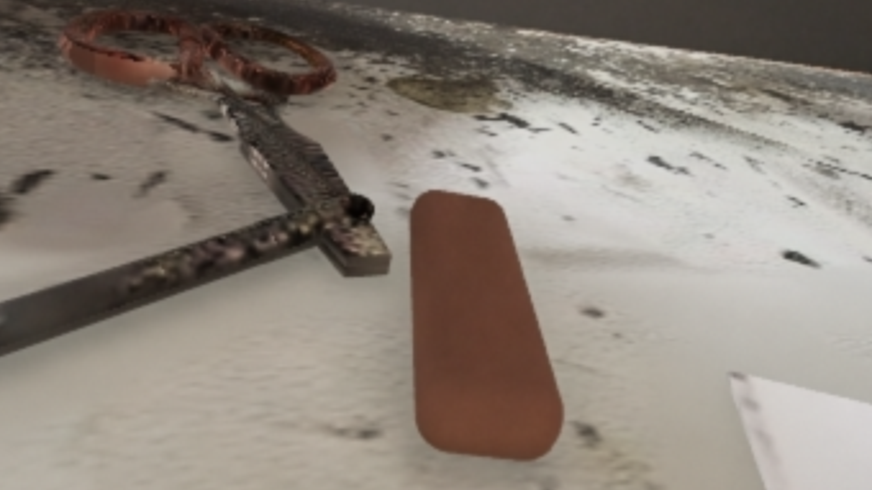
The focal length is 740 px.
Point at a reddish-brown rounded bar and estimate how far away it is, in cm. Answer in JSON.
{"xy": [516, 406], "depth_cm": 11.3}
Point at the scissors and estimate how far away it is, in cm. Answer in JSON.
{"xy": [178, 75], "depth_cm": 24.2}
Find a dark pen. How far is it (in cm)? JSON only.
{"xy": [180, 265], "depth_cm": 13.9}
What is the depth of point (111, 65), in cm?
23.5
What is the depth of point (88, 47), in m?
0.237
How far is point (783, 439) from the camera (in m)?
0.135
